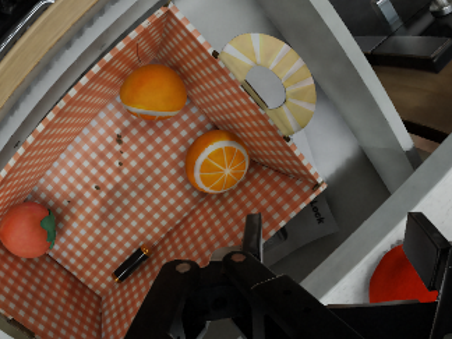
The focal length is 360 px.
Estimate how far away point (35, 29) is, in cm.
14.9
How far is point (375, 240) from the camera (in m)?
0.253
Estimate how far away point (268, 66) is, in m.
0.223
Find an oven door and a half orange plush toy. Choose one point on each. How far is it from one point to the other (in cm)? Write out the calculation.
Oven door: at (368, 18), depth ≈ 56.0 cm
Half orange plush toy: at (221, 156), depth ≈ 29.0 cm
Offset across the image ≈ 37.3 cm
Depth offset = 56.0 - 29.0 = 27.0 cm
Straight-line distance = √(offset across the image² + depth offset²) = √(37.3² + 27.0²) = 46.0 cm
